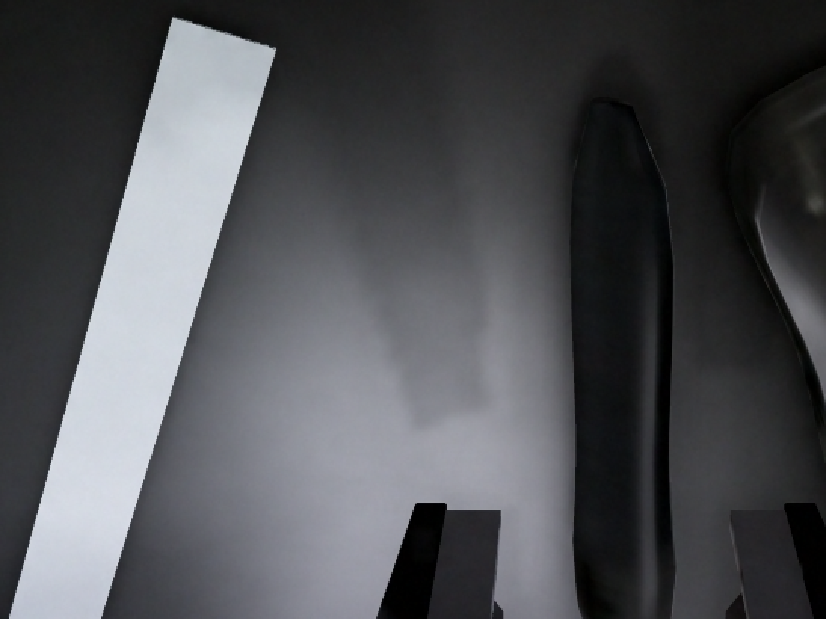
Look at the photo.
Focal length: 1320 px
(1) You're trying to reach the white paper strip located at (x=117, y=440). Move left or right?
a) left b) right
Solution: a)
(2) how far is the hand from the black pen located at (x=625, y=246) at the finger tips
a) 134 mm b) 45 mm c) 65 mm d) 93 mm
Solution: b)
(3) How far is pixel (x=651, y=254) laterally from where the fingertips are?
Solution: 5 mm right.
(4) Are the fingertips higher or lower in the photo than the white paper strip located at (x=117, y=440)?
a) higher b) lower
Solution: b)
